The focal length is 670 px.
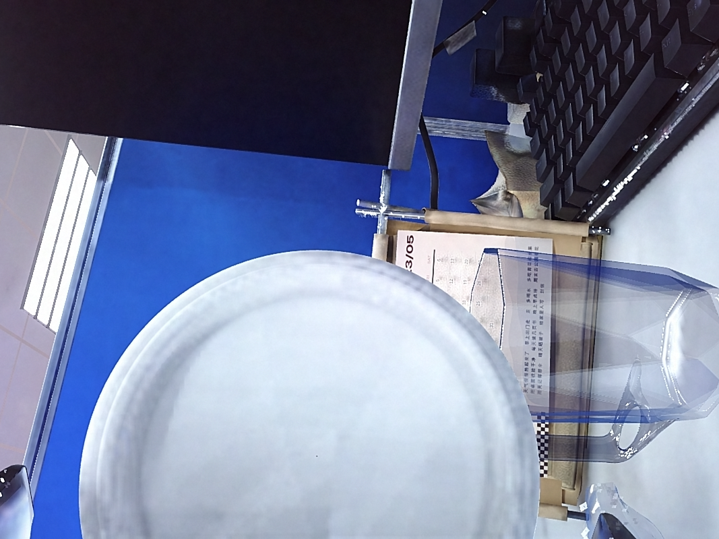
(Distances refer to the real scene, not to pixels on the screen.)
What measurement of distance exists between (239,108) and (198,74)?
0.112ft

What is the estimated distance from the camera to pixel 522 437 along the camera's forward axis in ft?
0.342

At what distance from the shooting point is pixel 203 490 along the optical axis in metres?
0.100

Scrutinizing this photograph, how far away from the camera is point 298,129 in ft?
1.468

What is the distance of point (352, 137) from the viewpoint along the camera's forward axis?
1.475 ft

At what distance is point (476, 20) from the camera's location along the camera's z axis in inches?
18.71

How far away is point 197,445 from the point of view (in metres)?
0.103

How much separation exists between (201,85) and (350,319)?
346mm

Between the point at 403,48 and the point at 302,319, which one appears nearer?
the point at 302,319

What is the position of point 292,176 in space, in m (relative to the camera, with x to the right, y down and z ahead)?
(-0.075, -0.104, 0.746)

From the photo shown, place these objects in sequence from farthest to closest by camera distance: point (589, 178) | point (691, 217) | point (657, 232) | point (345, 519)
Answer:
point (589, 178), point (657, 232), point (691, 217), point (345, 519)

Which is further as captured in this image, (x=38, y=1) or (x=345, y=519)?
(x=38, y=1)

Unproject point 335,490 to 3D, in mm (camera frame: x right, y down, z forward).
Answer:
(-4, 33, 101)

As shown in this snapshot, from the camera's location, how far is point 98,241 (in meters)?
0.709

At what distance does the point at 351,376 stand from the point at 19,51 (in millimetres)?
392

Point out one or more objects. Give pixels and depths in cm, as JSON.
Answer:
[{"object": "transparent plastic cup", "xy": [672, 361], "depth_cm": 27.3}]

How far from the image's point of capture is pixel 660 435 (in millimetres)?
344

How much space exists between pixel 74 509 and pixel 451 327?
607 millimetres
